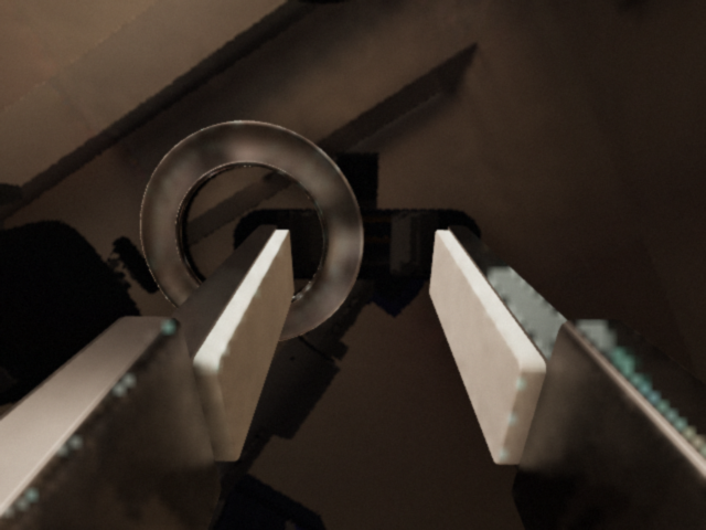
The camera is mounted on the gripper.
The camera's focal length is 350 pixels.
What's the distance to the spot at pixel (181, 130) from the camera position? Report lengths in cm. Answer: about 9.9 centimeters
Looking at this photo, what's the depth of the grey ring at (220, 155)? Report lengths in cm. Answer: about 9.9 centimeters
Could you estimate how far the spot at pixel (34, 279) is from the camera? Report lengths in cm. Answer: about 10.9 centimeters
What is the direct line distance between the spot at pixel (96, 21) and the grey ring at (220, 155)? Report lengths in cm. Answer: about 4.6 centimeters
